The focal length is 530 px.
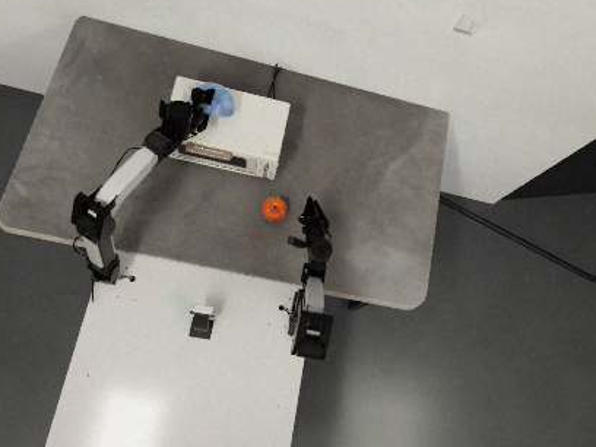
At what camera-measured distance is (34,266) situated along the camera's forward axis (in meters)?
2.382

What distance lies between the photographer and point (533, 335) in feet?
8.410

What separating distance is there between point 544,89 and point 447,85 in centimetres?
32.0

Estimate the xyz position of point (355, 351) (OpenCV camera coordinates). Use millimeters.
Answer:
(272, 595, 2443)

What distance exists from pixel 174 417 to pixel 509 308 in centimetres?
175.2

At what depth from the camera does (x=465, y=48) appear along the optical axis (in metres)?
1.606

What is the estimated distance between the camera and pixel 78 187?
173.2 centimetres

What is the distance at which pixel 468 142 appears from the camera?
2.159 meters

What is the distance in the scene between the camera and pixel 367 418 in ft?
7.775

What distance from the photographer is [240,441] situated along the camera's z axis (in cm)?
156.8

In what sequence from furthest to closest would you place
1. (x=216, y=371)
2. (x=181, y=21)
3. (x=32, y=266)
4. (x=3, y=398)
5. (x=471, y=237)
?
(x=471, y=237)
(x=32, y=266)
(x=3, y=398)
(x=181, y=21)
(x=216, y=371)

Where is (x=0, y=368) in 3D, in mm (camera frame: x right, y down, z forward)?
(-1215, 596, 2261)

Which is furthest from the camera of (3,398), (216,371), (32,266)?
(32,266)

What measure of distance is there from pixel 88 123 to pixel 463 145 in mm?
1452

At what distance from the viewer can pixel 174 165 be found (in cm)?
178.8

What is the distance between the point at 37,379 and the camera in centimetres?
226.6

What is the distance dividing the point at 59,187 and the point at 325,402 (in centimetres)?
142.3

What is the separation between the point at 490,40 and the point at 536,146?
0.702m

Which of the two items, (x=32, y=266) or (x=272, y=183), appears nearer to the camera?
(x=272, y=183)

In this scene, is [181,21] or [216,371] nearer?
[216,371]

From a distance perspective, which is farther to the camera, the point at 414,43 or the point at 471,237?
the point at 471,237

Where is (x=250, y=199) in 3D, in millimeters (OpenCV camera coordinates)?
(-157, -81, 1788)

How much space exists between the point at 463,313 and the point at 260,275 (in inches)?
50.43
